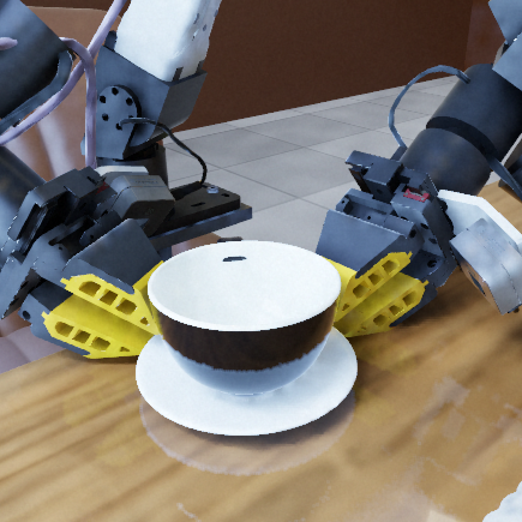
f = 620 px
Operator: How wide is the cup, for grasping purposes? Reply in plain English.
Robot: The width across the cup works out to 93 millimetres.
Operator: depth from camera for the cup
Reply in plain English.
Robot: The distance between the camera and the cup comes out to 391 millimetres.
